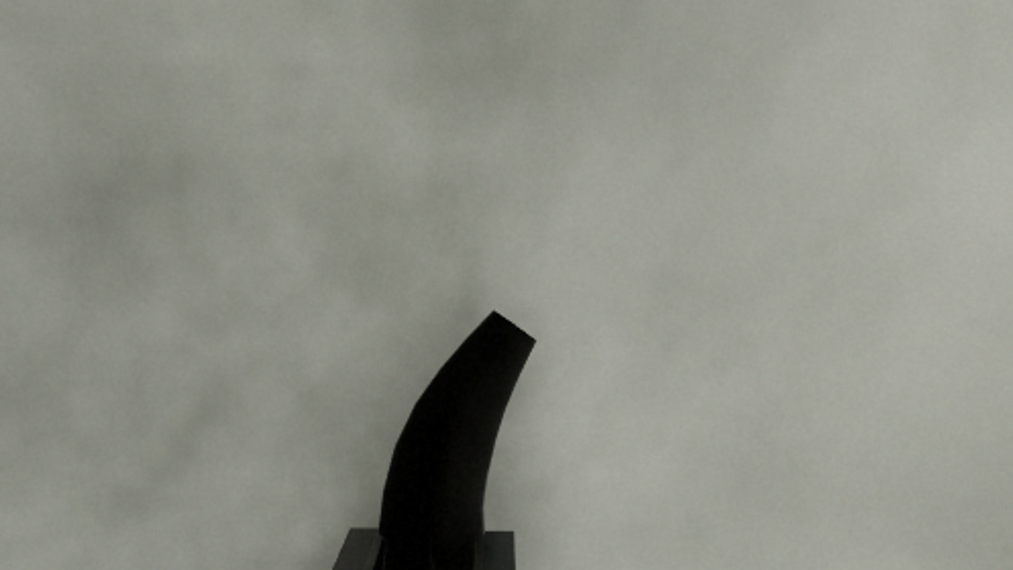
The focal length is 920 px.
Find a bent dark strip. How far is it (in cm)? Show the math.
Position in the image: (443, 485)
Edge pixels: (381, 515), (484, 532)
Size in the image = sqrt((484 - 381)**2 + (532 - 515)**2) = 104 px
Actual size ~ 1.7 cm
Distance = focal length * actual size / size in the image = 920 * 1.7 / 104 = 15.0 cm
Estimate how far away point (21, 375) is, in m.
0.19
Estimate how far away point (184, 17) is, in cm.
17.5
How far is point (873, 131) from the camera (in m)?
0.17
